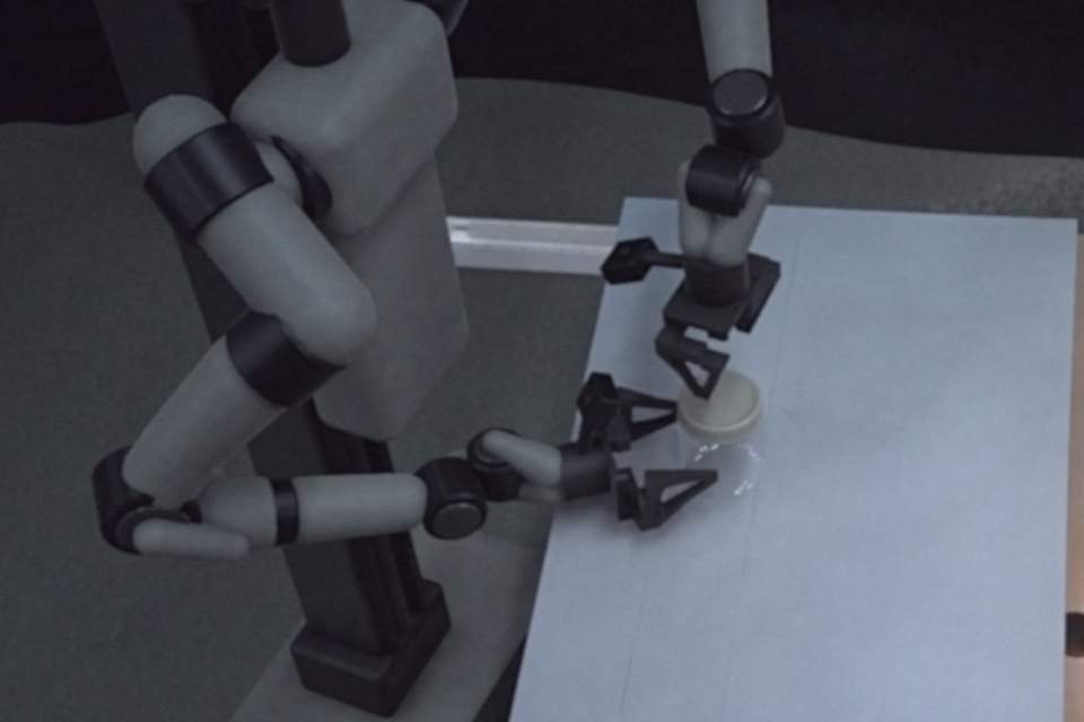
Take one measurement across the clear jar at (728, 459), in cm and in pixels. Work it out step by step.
Real size ≈ 8.2 cm
Opposite edges: (682, 462), (766, 458)
Size in pixels = √((766 − 682)² + (462 − 458)²) = 84 px
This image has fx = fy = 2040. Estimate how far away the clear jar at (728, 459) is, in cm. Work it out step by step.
Distance from the camera = focal length × real size / size in pixels = 2040 × 8.2 / 84 = 199.1 cm
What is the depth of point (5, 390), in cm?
307.4
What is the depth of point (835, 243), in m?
2.234
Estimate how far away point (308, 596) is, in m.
2.345
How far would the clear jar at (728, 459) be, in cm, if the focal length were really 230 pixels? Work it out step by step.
Distance from the camera = focal length × real size / size in pixels = 230 × 8.2 / 84 = 22.5 cm
